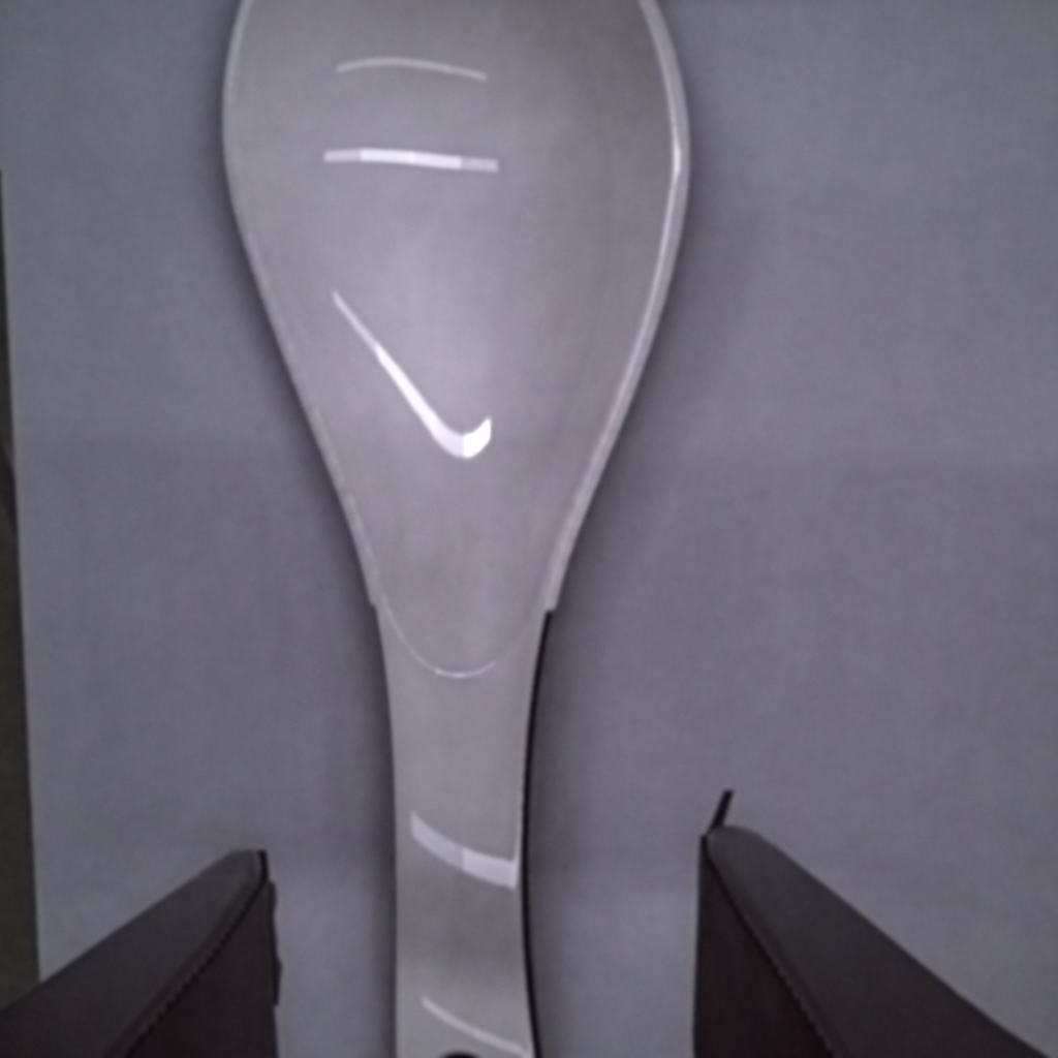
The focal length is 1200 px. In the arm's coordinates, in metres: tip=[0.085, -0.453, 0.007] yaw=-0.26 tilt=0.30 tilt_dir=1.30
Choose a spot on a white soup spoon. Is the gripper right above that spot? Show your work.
White soup spoon: pixel (447, 276)
Spot straight below the gripper: (497, 794)
Gap right in the picture ≈ -0.005 m
Gap up in the picture ≈ 0.050 m
Picture right, in the arm's axes = (cos(yaw), sin(yaw)) = (cos(-0.26), sin(-0.26)) = (0.966, -0.257)
Picture up, in the arm's axes = (-sin(yaw), cos(yaw)) = (0.257, 0.966)
Move = gap right · picture right + gap up · picture up = -0.005 · (0.966, -0.257) + 0.050 · (0.257, 0.966) = (0.008, 0.050) m
New position = tip + move = (0.085, -0.453) + (0.008, 0.050) = (0.093, -0.403) m
Distance to move = √(0.008² + 0.050²) = 0.051 m
Lined up (within 0.02 m)? 0.051 ≥ 0.02, so no
